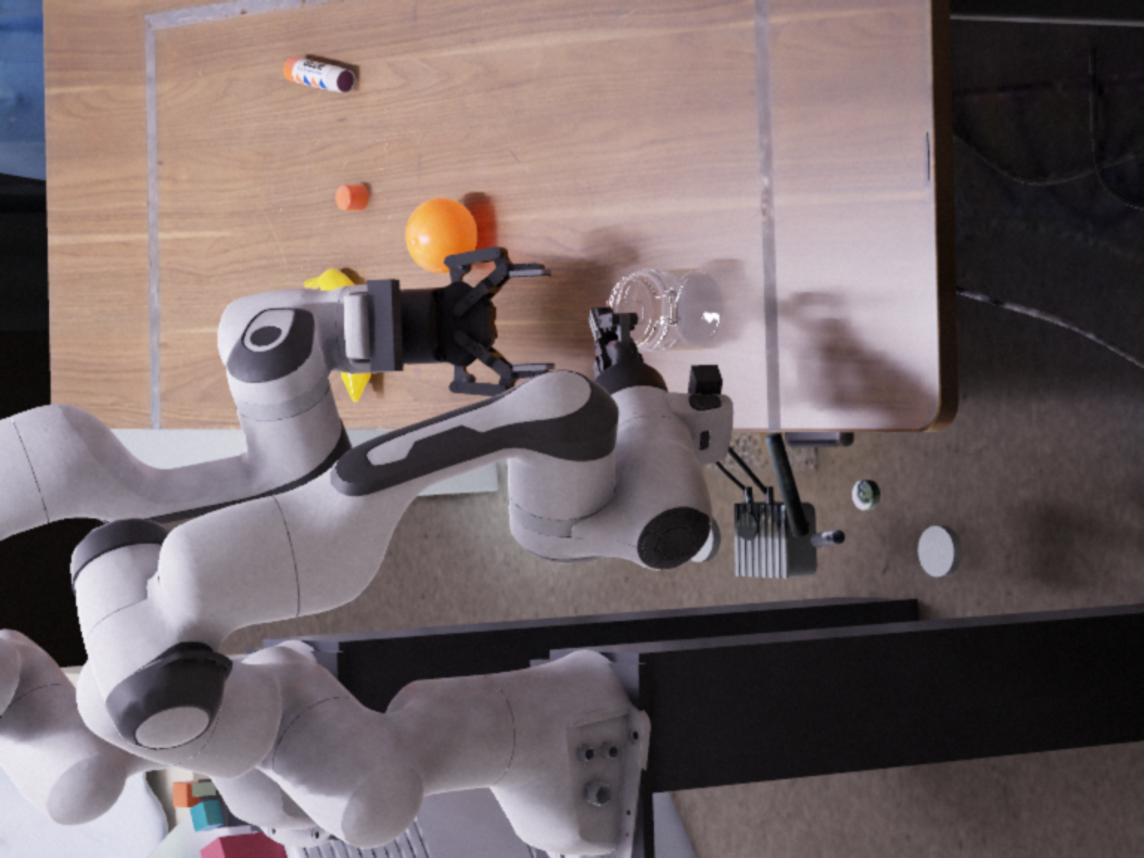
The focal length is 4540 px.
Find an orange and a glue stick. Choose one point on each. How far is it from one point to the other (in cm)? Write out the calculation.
Orange: at (431, 230), depth: about 464.2 cm
Glue stick: at (326, 81), depth: about 483.8 cm
Difference across the image: about 20.4 cm
Depth difference = 483.8 - 464.2 = 19.6 cm
Total distance = sqrt(difference across the image^2 + depth difference^2) = sqrt(20.4^2 + 19.6^2) = 28.3 cm
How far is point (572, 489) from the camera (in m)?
4.037
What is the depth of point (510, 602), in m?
6.056
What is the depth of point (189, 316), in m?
5.093
